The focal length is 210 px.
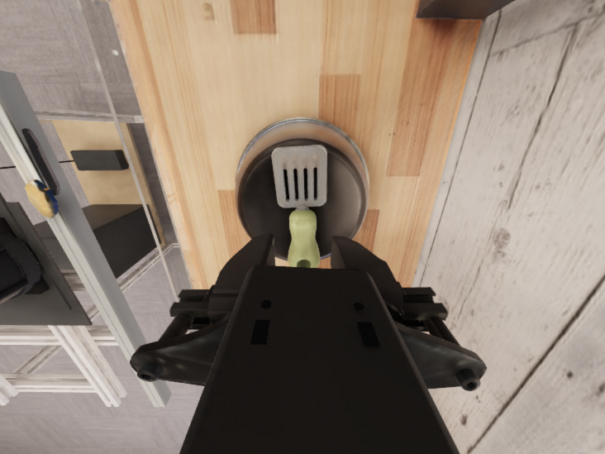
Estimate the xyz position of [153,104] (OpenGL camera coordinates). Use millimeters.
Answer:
(-117, 96, -165)

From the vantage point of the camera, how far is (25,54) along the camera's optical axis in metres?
0.634

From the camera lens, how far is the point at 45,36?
616mm

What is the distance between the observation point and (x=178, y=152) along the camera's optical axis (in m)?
0.179

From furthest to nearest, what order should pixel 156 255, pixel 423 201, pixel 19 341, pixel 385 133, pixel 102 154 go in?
pixel 156 255
pixel 102 154
pixel 19 341
pixel 423 201
pixel 385 133

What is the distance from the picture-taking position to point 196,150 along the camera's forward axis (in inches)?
7.04

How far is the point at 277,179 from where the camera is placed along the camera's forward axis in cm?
13.2

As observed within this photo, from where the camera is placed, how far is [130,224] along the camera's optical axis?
655mm

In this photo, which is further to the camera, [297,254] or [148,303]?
[148,303]

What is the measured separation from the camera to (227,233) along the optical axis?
0.212 metres

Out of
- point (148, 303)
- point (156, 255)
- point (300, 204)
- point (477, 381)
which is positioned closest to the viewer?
point (477, 381)

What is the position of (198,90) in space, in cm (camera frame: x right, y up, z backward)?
(-7.9, 10.4, -16.1)

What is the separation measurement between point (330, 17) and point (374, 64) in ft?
0.138

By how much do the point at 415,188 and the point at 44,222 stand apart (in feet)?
3.020

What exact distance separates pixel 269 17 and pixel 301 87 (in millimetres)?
45

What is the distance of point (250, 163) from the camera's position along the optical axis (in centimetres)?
13.8

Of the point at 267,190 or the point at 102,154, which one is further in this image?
the point at 102,154

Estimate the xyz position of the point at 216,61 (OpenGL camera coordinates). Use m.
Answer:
(-0.063, 0.120, -0.153)

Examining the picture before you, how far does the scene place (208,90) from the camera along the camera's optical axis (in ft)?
0.527

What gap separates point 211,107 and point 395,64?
5.55 inches

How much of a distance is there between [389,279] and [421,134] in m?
0.150

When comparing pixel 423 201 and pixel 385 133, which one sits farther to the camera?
pixel 423 201

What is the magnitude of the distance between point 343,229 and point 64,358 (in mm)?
1982
